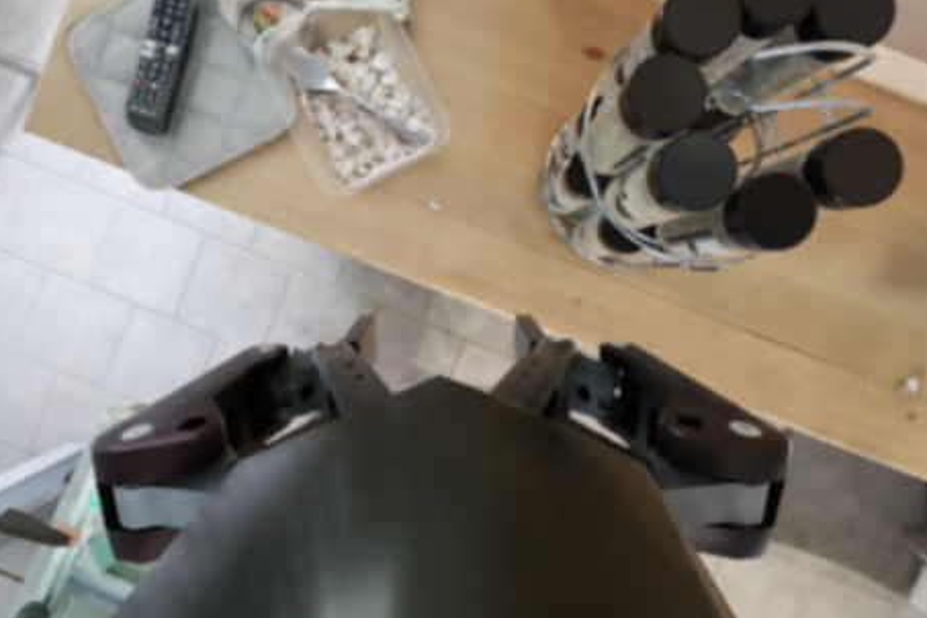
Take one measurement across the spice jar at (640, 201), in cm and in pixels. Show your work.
True span: about 3.8 cm
Endpoints: (626, 172), (651, 224)
Span in pixels = sqrt((651 - 626)^2 + (224 - 172)^2) = 58 px
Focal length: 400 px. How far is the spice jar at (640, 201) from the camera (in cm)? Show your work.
Depth = focal length * true span / span in pixels = 400 * 3.8 / 58 = 26.2 cm
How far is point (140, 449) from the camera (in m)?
0.078
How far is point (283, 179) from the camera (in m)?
0.456
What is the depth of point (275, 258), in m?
1.337
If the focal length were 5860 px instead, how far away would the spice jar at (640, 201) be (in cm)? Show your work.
Depth = focal length * true span / span in pixels = 5860 * 3.8 / 58 = 383.9 cm
